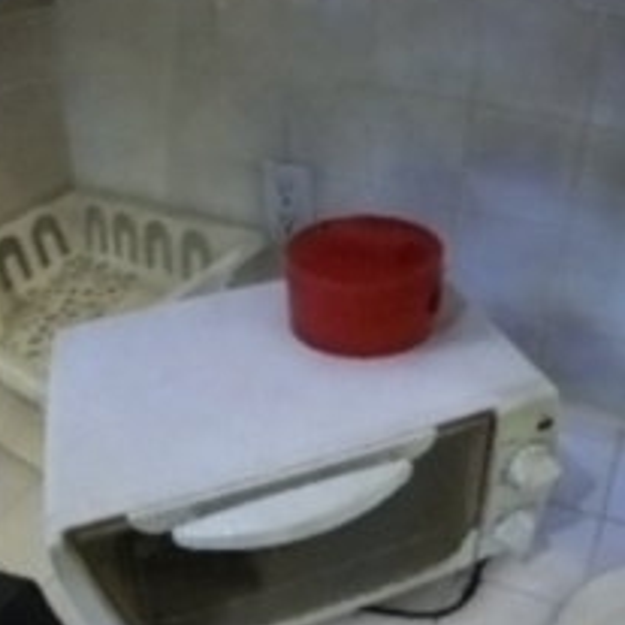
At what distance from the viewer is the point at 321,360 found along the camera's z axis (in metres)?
0.420

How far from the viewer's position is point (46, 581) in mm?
498

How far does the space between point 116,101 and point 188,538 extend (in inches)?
27.66

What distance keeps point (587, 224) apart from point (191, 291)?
423 mm

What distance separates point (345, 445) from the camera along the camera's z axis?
34.9 cm

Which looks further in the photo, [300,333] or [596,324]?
[596,324]

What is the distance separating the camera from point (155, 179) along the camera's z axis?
33.21 inches

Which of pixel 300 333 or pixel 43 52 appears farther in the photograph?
pixel 43 52

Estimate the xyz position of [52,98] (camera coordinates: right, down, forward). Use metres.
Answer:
(-0.440, -0.338, 0.871)

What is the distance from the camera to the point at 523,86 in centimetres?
49.7

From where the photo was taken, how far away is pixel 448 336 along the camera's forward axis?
0.435 metres

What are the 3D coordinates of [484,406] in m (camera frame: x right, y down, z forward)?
(0.111, 0.061, 0.367)

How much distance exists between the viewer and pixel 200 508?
324 mm

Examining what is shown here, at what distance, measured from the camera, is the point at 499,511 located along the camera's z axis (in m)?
0.421

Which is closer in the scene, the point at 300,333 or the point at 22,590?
the point at 22,590

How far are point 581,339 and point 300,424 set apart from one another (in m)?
0.371

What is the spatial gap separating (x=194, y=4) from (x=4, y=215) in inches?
17.63

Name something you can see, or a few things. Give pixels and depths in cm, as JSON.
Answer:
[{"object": "red round container", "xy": [348, 303], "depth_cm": 39.1}, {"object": "white toaster oven", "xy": [221, 526], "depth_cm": 30.9}]
